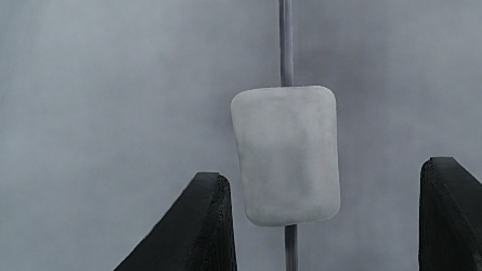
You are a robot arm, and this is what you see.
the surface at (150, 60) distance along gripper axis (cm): 7.9
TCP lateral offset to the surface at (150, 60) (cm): 4.4 to the left
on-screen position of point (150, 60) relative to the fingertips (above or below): above
